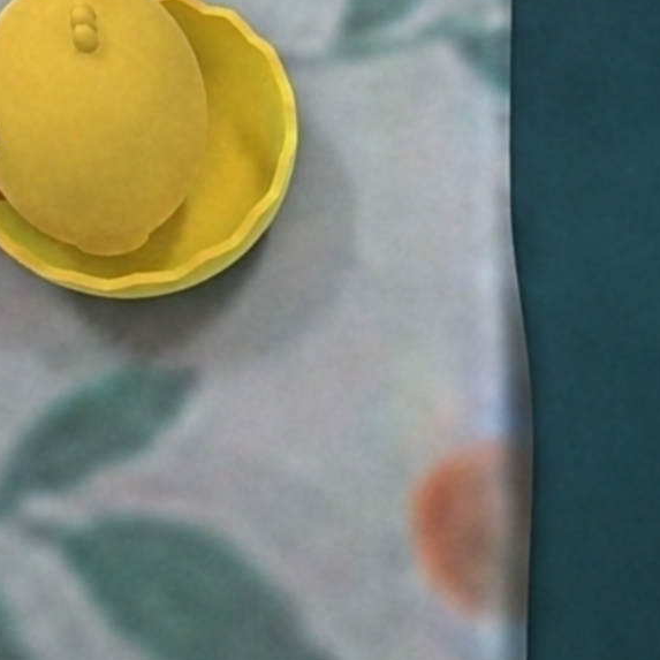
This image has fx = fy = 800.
Not the pixel distance, the real one: how far is the spot at 530,144 from the yellow toy bird located at 128,85?

Around 68 millimeters

Which sits in front relative to the camera, the yellow toy bird located at 128,85 or the spot at 281,240?

The yellow toy bird located at 128,85

What is the distance between the camera and the spot at 464,649?

Around 107 millimeters

